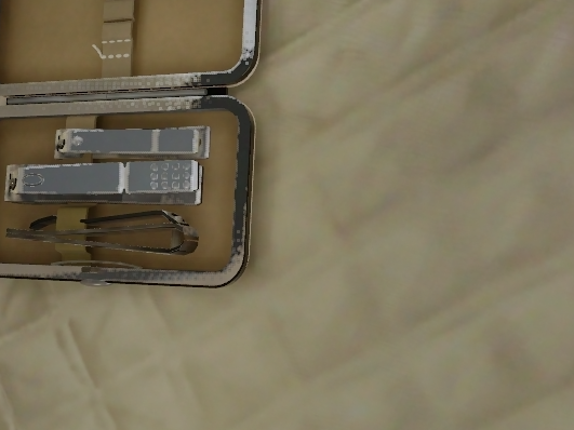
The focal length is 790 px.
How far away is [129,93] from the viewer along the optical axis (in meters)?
0.259

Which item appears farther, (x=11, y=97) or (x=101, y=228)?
(x=11, y=97)

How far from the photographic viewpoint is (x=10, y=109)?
275 millimetres

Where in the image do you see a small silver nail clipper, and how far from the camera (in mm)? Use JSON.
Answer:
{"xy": [162, 145], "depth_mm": 252}

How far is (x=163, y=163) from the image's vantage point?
25.1cm

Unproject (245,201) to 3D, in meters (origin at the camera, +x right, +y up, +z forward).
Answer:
(-0.013, 0.004, 0.240)

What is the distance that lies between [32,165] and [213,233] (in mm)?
69

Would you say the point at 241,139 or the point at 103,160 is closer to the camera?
the point at 241,139

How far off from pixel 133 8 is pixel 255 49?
0.164 feet

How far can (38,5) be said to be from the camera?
0.282m

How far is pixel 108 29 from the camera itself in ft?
0.875

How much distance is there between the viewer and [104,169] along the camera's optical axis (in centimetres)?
25.5

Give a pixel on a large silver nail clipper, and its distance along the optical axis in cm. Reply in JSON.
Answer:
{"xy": [49, 180], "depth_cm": 25.8}

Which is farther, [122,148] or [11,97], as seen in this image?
[11,97]

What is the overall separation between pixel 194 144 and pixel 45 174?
5.1 centimetres

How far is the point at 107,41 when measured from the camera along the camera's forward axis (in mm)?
268

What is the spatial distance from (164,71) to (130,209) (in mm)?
47

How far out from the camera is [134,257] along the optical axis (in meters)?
0.257

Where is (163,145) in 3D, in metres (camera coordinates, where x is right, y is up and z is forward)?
(-0.039, 0.022, 0.252)
